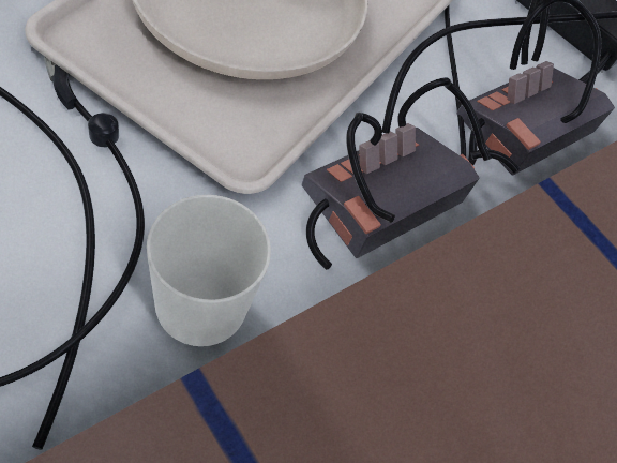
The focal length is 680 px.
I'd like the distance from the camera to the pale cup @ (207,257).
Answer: 40.7 centimeters
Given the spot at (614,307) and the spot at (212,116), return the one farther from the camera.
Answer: The spot at (212,116)
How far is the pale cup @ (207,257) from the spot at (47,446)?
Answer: 13.5 centimeters
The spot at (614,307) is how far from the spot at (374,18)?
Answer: 31.3 centimeters
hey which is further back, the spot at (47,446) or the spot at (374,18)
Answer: The spot at (374,18)
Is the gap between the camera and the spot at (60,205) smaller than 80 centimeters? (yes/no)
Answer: Yes
